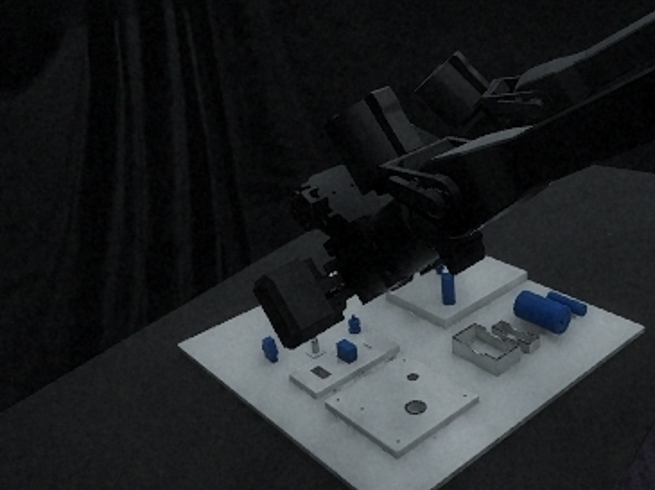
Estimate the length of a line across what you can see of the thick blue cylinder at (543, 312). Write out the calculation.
Real size ~ 6.4 cm
Opposite edges: (515, 301), (568, 322)
Size in the image = sqrt((568 - 515)**2 + (322 - 301)**2) = 57 px
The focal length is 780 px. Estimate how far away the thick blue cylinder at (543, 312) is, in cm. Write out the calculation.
Depth = focal length * real size / size in the image = 780 * 6.4 / 57 = 87.6 cm
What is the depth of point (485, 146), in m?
0.489
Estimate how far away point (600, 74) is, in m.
0.795
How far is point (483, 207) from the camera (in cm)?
49.4
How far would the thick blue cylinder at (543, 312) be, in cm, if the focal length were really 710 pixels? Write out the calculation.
Depth = focal length * real size / size in the image = 710 * 6.4 / 57 = 79.7 cm
